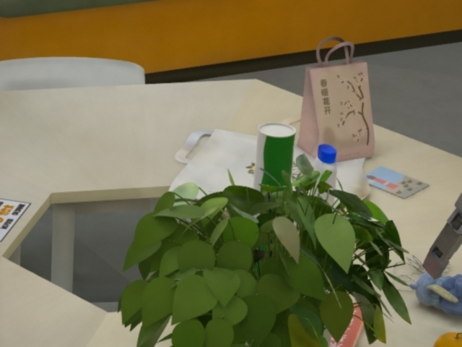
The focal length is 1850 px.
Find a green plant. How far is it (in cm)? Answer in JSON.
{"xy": [224, 315], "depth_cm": 288.3}
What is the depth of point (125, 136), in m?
4.22
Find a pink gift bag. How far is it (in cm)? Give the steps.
Location: (349, 109)
Opposite edges: (303, 95), (371, 103)
Apparent size = sqrt((371 - 303)**2 + (103 - 95)**2) = 68 px
True size ~ 15.9 cm
Distance from the camera = focal length * true size / apparent size = 1850 * 15.9 / 68 = 432.6 cm
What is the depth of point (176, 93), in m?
4.50
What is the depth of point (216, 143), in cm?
419.2
